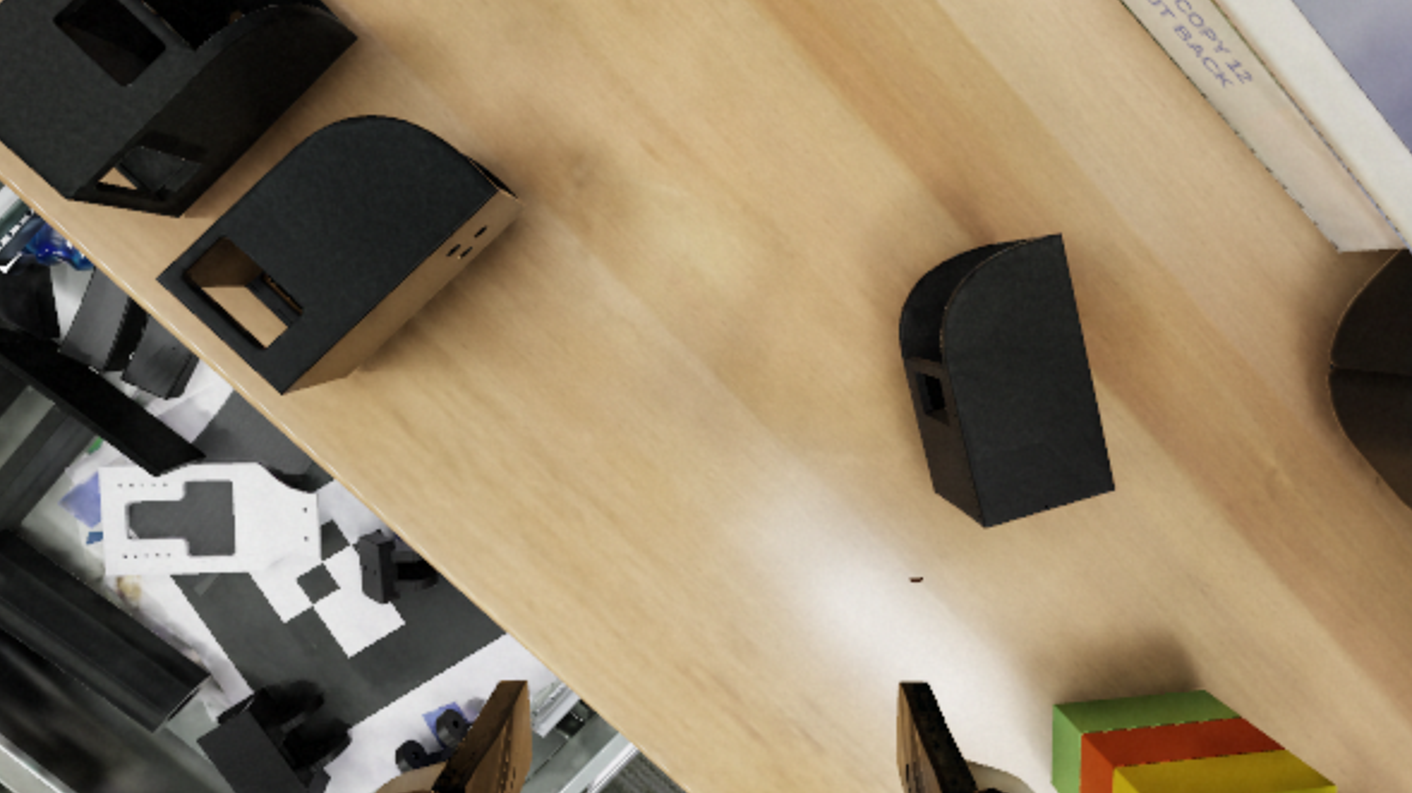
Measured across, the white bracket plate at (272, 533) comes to 7.0 cm.
